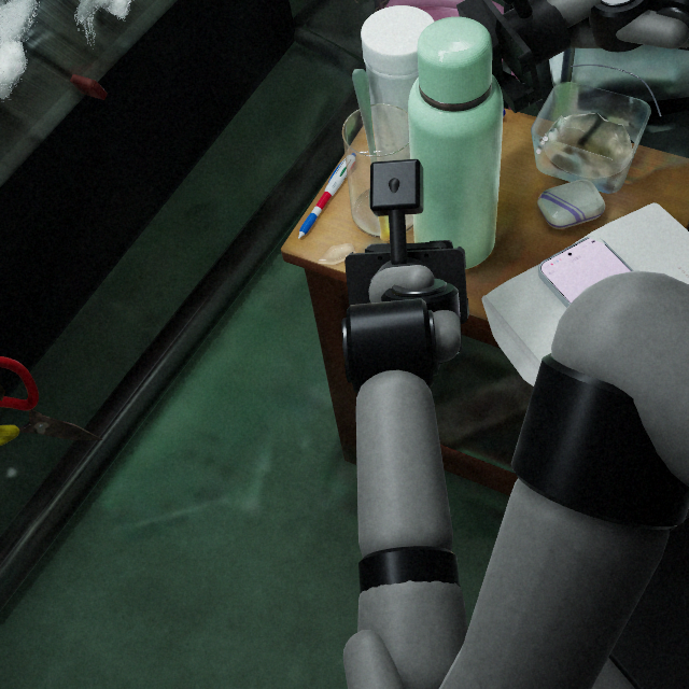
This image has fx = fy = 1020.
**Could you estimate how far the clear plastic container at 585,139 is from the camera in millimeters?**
1058

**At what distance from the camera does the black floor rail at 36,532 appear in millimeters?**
1351

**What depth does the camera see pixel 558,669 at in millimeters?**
499

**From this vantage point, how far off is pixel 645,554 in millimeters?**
482

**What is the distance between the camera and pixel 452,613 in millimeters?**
621

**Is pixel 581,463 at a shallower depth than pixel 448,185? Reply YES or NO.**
YES

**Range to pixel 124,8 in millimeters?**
913

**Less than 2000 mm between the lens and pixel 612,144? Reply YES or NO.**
YES

